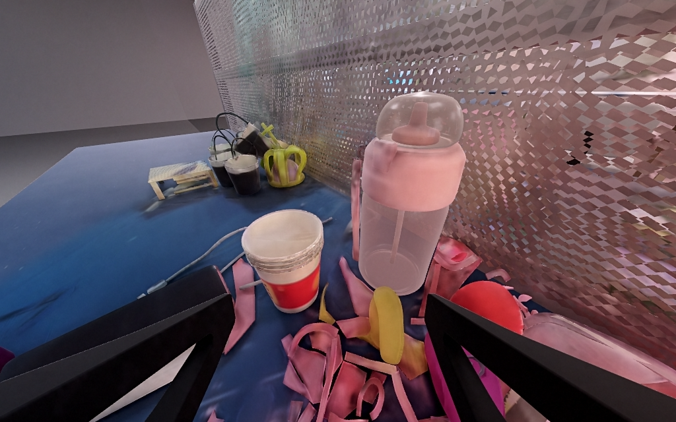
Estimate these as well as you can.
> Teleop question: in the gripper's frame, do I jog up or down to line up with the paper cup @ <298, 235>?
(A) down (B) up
(A) down
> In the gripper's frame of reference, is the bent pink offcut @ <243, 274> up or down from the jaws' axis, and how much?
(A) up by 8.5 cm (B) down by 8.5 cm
(B) down by 8.5 cm
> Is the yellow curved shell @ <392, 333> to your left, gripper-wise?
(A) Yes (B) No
(B) No
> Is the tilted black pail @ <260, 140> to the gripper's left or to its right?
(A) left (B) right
(A) left
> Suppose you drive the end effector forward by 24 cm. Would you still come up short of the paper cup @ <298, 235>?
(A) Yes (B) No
(B) No
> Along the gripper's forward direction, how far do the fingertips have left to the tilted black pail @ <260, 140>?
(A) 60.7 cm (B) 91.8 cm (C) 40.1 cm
(C) 40.1 cm
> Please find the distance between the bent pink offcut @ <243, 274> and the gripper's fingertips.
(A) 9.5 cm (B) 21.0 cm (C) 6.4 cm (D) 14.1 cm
(B) 21.0 cm
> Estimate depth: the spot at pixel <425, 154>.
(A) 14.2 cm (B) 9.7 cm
(A) 14.2 cm
